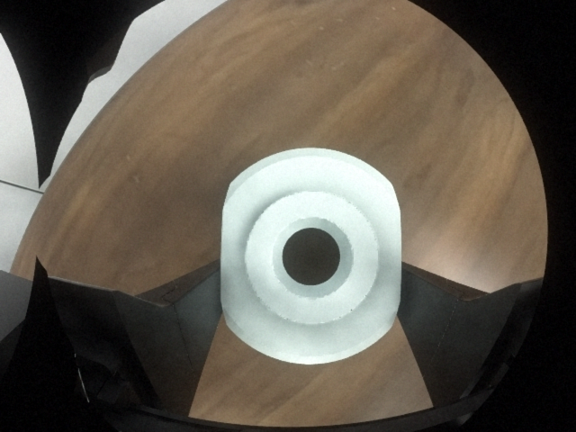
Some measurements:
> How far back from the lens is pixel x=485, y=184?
16.2 centimeters
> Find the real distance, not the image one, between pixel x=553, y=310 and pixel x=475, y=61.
29.9 centimeters
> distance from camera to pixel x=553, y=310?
0.9 centimeters
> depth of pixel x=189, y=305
7.1 centimeters
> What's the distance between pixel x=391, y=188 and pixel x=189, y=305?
8.9 centimeters
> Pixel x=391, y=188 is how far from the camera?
10.1 centimeters
